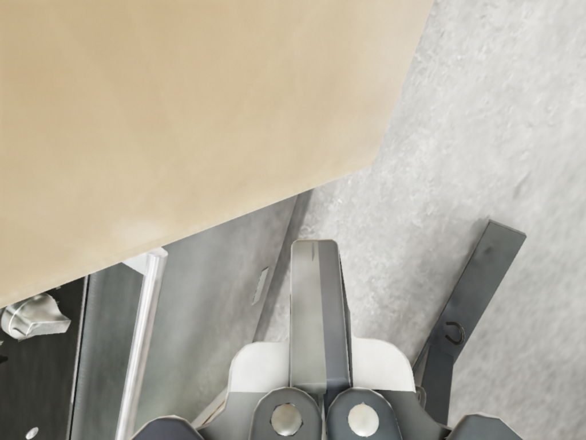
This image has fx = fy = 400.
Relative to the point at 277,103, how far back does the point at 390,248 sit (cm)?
80.9
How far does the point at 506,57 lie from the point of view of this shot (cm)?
71.0
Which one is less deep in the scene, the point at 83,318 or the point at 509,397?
point at 83,318
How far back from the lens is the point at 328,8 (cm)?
6.8
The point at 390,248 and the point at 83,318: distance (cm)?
64.9
